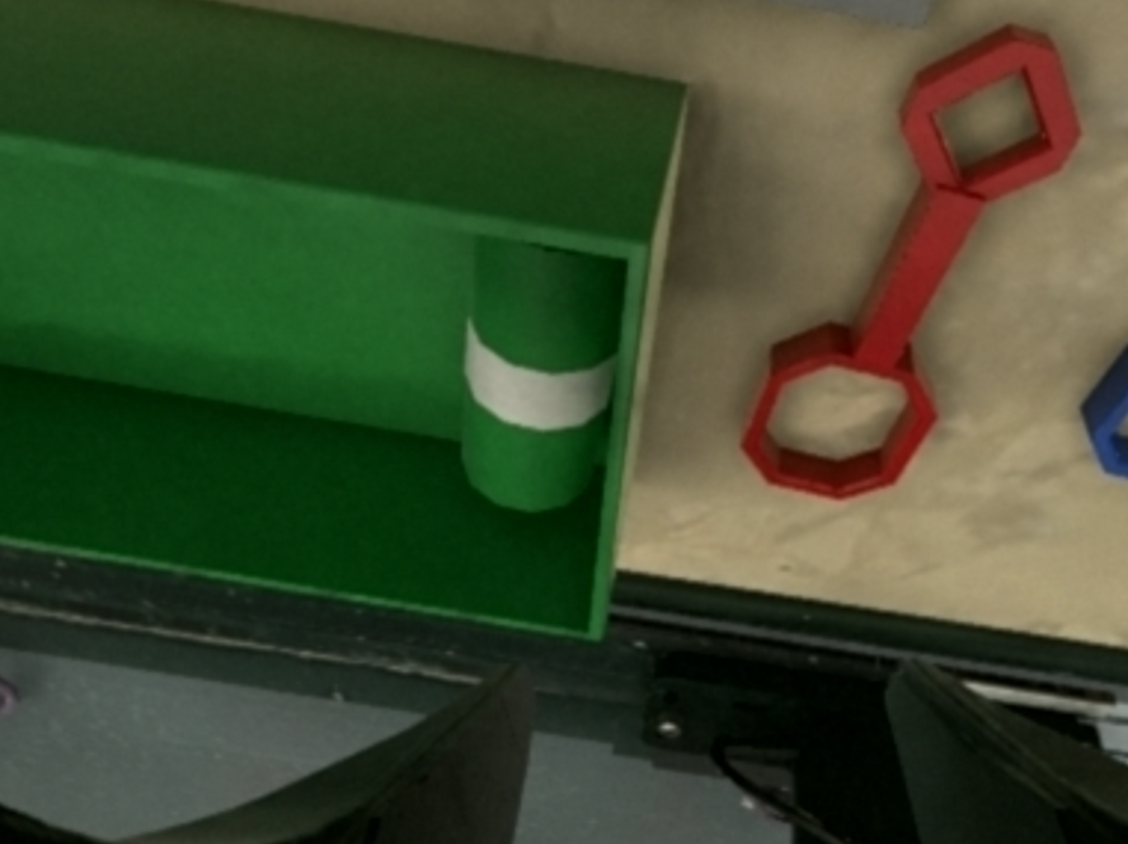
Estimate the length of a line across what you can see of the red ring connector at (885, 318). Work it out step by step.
True size ≈ 14.3 cm
Endpoints: (798, 491), (1033, 29)
Apparent size = √((1033 - 798)² + (491 - 29)²) = 518 px
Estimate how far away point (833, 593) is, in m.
0.34
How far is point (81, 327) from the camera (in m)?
0.27
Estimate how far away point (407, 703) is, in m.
0.44
